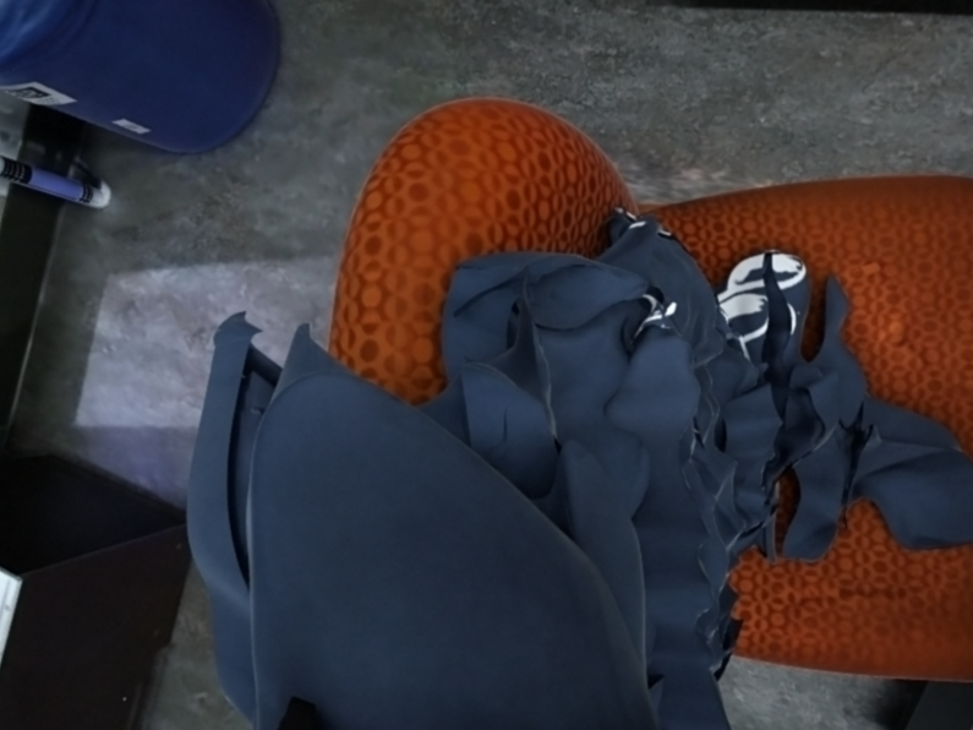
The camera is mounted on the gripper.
**How far in front of the end effector tip, along its axis, is point (568, 355) (mm)? Say it as you would aloud.**
One hundred seventy-one millimetres

**What forward advance puts the fingertips level with point (359, 203) (mm)? Say it as you would aloud.**
Two hundred twenty-one millimetres

**I need to know whether point (703, 628) is less than 480 millimetres from the hand's fingertips.**
Yes

**What's the horizontal offset of point (568, 355) from the tool tip in this view (mm)? Say it as you would aloud.**
Sixty-four millimetres right

**Does aligning the hand with point (359, 203) involve moving right?**
No

